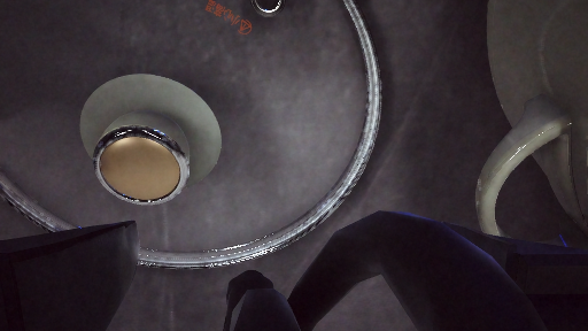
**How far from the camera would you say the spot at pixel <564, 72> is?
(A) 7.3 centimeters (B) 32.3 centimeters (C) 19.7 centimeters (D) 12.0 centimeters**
C

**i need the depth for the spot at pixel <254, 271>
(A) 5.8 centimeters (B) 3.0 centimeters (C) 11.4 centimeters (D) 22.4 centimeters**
C

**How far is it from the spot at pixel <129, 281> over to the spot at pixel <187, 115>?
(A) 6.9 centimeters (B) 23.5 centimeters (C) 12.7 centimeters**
C

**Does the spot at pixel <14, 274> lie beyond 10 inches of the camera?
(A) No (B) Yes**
A

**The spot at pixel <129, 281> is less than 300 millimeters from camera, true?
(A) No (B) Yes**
B

